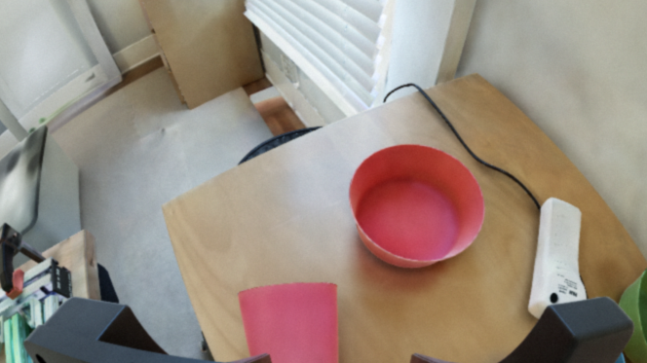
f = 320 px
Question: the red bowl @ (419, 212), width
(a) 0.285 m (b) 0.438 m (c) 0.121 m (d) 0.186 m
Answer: (c) 0.121 m

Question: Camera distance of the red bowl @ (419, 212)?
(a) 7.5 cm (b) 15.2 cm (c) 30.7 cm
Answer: (c) 30.7 cm

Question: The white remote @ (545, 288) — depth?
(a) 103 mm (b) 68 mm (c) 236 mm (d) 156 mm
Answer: (c) 236 mm

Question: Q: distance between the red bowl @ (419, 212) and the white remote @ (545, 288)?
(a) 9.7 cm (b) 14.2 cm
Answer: (b) 14.2 cm

